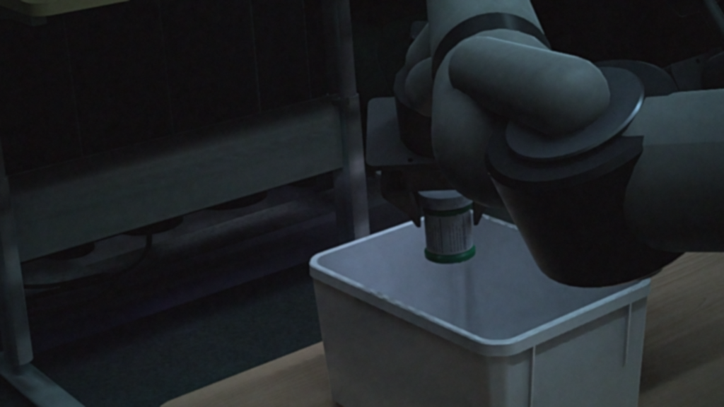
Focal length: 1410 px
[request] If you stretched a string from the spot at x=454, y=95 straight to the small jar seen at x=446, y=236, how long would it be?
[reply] The distance is about 1.3ft.
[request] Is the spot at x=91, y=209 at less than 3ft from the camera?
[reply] no
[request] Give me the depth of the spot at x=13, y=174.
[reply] About 8.0ft.
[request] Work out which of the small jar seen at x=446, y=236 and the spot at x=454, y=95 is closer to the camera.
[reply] The spot at x=454, y=95.
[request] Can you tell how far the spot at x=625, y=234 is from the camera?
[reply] Depth: 1.9ft.
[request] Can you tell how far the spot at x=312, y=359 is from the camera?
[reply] It's roughly 4.2ft from the lens.
